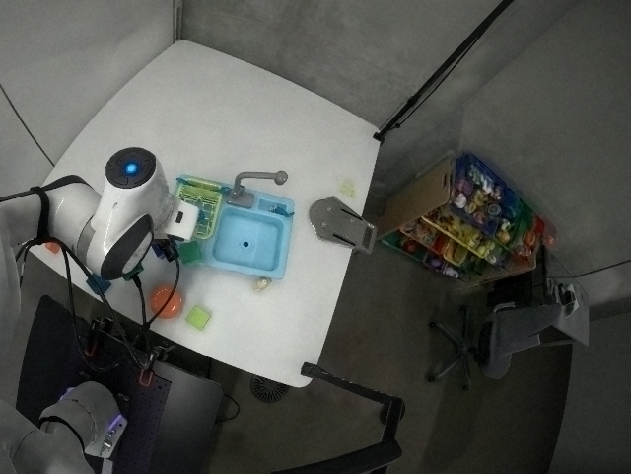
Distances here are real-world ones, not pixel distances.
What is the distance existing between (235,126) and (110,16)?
699 millimetres

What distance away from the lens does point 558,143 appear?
38.81 inches

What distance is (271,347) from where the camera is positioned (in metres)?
0.810

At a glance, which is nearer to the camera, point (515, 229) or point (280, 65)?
point (280, 65)

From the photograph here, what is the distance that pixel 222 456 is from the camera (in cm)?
110.7

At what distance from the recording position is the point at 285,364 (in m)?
0.806

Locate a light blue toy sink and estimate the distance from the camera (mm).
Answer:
[245,250], 841 mm

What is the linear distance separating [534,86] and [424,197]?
0.815 metres

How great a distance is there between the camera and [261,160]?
3.283ft

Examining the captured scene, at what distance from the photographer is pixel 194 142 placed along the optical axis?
3.030ft

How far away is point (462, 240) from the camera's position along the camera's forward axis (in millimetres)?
1526

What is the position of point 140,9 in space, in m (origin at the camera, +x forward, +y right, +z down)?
(0.652, -0.691, -0.897)

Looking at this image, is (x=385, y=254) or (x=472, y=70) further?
(x=385, y=254)

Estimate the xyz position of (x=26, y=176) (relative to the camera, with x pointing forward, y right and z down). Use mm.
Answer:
(542, -995, -208)

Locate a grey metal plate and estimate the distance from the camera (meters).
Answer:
(331,217), 1.007 meters

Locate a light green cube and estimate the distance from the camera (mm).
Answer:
(194,318), 707 mm

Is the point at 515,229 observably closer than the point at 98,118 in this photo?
No

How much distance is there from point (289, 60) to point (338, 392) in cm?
180.8

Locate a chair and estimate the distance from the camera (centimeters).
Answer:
[525,319], 133.0 centimeters

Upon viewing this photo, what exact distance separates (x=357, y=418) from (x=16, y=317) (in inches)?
69.91

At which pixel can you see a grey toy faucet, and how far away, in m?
(245,198), 0.811 m

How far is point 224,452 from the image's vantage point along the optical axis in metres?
1.120
